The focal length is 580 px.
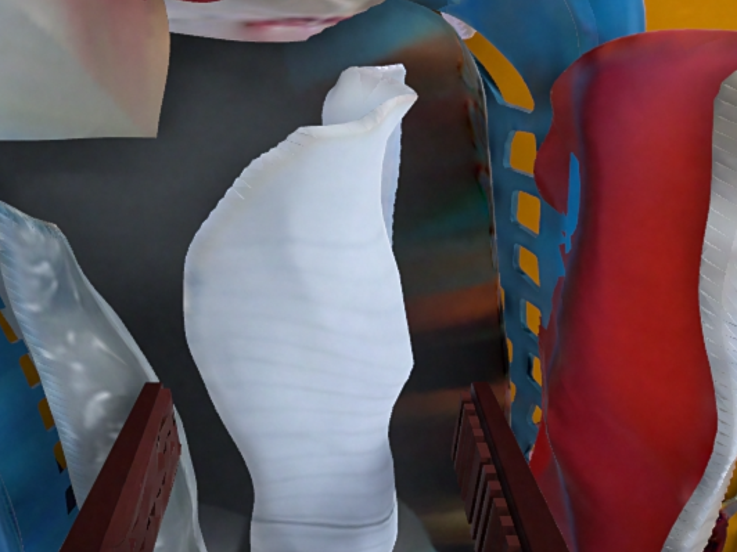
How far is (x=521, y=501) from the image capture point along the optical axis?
0.344 ft

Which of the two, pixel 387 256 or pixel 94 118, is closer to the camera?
pixel 387 256

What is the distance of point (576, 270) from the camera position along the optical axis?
15.6 cm

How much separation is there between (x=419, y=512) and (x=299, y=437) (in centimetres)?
10.9

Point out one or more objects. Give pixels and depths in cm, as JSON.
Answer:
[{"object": "bubble wrap bag", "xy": [87, 381], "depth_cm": 13.5}]

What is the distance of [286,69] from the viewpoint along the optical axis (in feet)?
0.562

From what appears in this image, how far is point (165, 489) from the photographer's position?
123mm

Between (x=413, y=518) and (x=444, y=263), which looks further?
(x=413, y=518)

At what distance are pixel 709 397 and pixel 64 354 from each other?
0.146 m

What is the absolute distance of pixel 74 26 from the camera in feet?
0.428

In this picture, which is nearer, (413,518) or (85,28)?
(85,28)

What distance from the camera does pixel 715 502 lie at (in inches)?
5.30

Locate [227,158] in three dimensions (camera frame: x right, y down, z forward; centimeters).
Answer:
(-4.3, -3.6, 17.6)

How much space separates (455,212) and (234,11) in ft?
0.285

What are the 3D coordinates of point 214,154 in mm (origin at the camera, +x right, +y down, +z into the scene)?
(-47, -37, 175)

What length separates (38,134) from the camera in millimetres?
149

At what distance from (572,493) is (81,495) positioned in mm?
142

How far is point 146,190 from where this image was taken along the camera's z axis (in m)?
0.176
